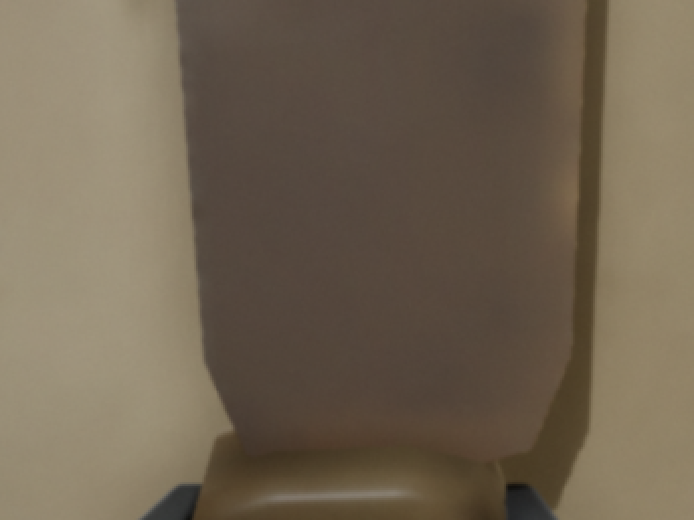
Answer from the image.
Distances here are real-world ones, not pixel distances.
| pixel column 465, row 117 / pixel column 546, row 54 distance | 0.3 inches |
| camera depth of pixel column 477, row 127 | 4.2 inches |
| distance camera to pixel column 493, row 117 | 4.2 inches |
